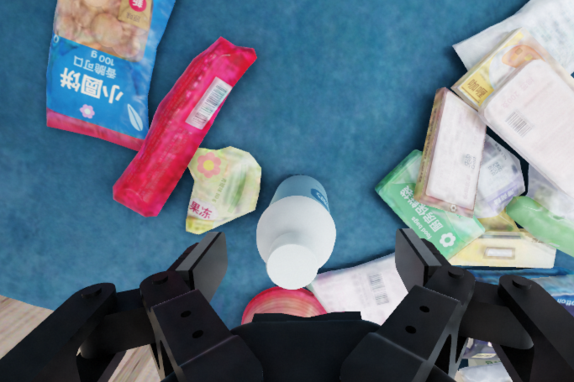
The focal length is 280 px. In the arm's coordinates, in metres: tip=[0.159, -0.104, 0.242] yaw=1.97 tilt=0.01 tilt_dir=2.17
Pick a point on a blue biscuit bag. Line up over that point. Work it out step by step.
Blue biscuit bag: at (92, 75)
Where the gripper would land: (311, 167)
Gap right in the image: about -0.231 m
Gap up in the image: about 0.107 m
Image right, in the arm's axes = (cos(yaw), sin(yaw)) = (cos(1.97), sin(1.97)) = (-0.389, 0.921)
Image up, in the arm's axes = (-sin(yaw), cos(yaw)) = (-0.921, -0.389)
Move = gap right * image right + gap up * image up = -0.231 * (-0.389, 0.921) + 0.107 * (-0.921, -0.389) = (-0.009, -0.254) m
Target = tip + move = (0.159, -0.104) + (-0.009, -0.254) = (0.150, -0.358) m
Length of the move = sqrt((-0.009)^2 + (-0.254)^2) = 0.254 m
Lined up before moving (within 0.02 m)? 0.254 >= 0.02, so no
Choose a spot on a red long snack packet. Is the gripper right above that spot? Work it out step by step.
Red long snack packet: at (181, 139)
Where the gripper would land: (311, 167)
Gap right in the image: about -0.136 m
Gap up in the image: about 0.040 m
Image right, in the arm's axes = (cos(yaw), sin(yaw)) = (cos(1.97), sin(1.97)) = (-0.389, 0.921)
Image up, in the arm's axes = (-sin(yaw), cos(yaw)) = (-0.921, -0.389)
Move = gap right * image right + gap up * image up = -0.136 * (-0.389, 0.921) + 0.040 * (-0.921, -0.389) = (0.016, -0.141) m
Target = tip + move = (0.159, -0.104) + (0.016, -0.141) = (0.175, -0.245) m
Length of the move = sqrt(0.016^2 + (-0.141)^2) = 0.142 m
Lined up (within 0.02 m)? 0.142 >= 0.02, so no
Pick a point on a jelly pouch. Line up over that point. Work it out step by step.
Jelly pouch: at (233, 167)
Where the gripper would land: (311, 167)
Gap right in the image: about -0.091 m
Gap up in the image: about 0.005 m
Image right, in the arm's axes = (cos(yaw), sin(yaw)) = (cos(1.97), sin(1.97)) = (-0.389, 0.921)
Image up, in the arm's axes = (-sin(yaw), cos(yaw)) = (-0.921, -0.389)
Move = gap right * image right + gap up * image up = -0.091 * (-0.389, 0.921) + 0.005 * (-0.921, -0.389) = (0.031, -0.086) m
Target = tip + move = (0.159, -0.104) + (0.031, -0.086) = (0.190, -0.190) m
Length of the move = sqrt(0.031^2 + (-0.086)^2) = 0.091 m
Lined up before moving (within 0.02 m)? 0.091 >= 0.02, so no
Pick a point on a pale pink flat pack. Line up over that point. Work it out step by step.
Pale pink flat pack: at (551, 135)
Where the gripper would land: (311, 167)
Gap right in the image: about 0.235 m
Gap up in the image: about 0.040 m
Image right, in the arm's axes = (cos(yaw), sin(yaw)) = (cos(1.97), sin(1.97)) = (-0.389, 0.921)
Image up, in the arm's axes = (-sin(yaw), cos(yaw)) = (-0.921, -0.389)
Move = gap right * image right + gap up * image up = 0.235 * (-0.389, 0.921) + 0.040 * (-0.921, -0.389) = (-0.128, 0.201) m
Target = tip + move = (0.159, -0.104) + (-0.128, 0.201) = (0.031, 0.097) m
Length of the move = sqrt((-0.128)^2 + 0.201^2) = 0.238 m
Lined up before moving (within 0.02 m)? 0.238 >= 0.02, so no
